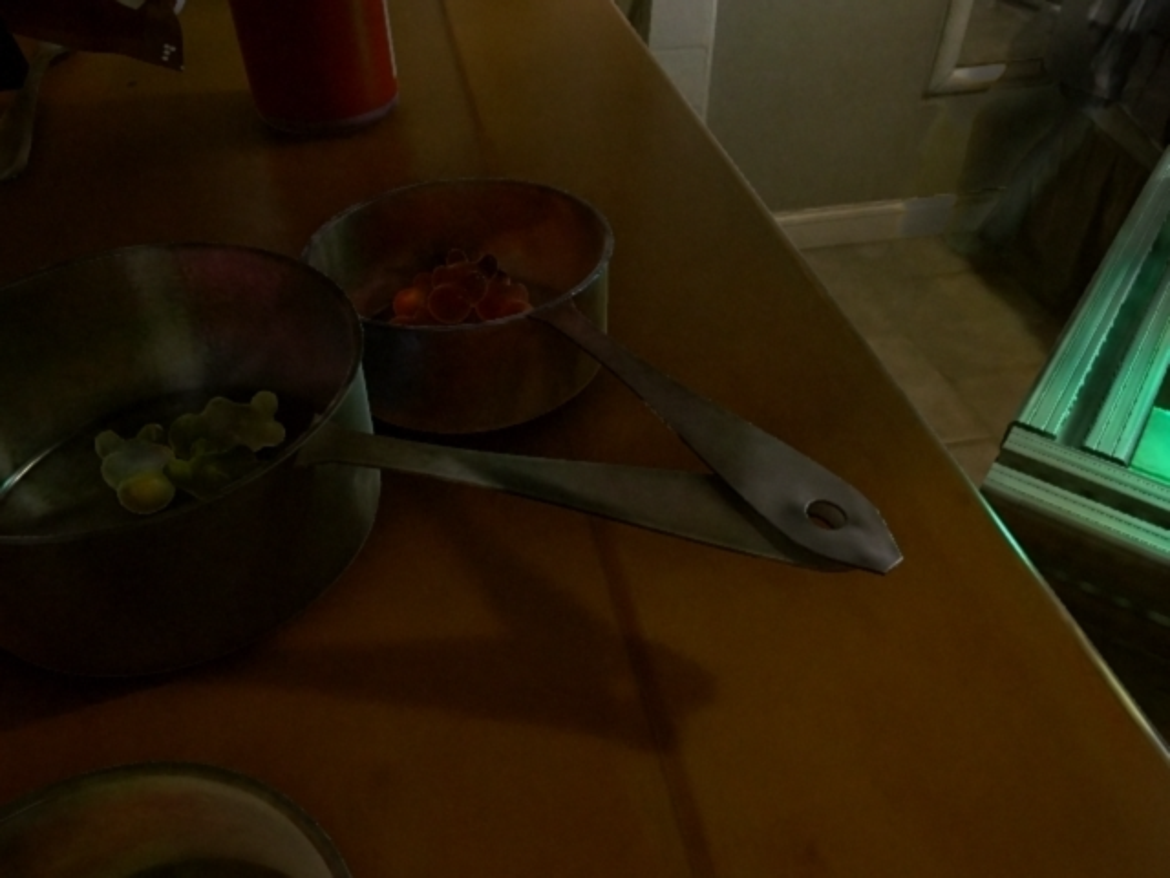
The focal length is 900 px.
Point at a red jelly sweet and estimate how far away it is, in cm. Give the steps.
Location: (452, 286)
Opposite edges: (435, 270), (484, 297)
Span in the image = √((484 − 435)² + (297 − 270)²) = 56 px
Physical span ≈ 1.3 cm
Depth = focal length × physical span ÷ span in the image = 900 × 1.3 ÷ 56 = 20.9 cm
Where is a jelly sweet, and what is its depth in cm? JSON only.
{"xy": [145, 496], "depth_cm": 18.0}
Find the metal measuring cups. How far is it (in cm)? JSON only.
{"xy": [523, 368], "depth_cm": 19.4}
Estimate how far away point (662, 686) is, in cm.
15.9
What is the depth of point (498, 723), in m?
0.15
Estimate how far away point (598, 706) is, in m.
0.16
